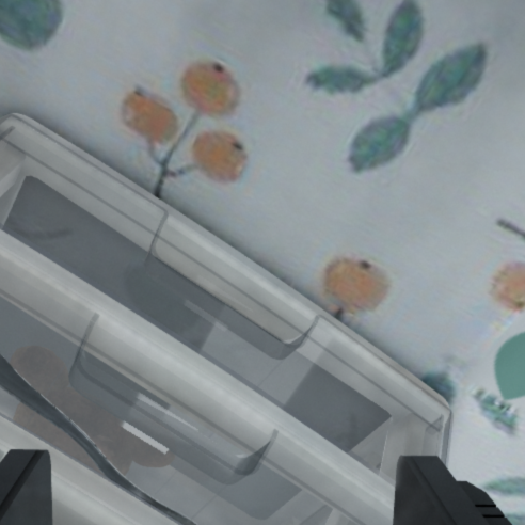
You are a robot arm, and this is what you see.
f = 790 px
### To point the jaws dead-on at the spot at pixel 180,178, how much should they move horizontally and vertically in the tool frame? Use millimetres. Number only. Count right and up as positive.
-16, 58

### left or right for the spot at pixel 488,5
right

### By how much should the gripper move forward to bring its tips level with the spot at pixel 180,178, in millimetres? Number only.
159

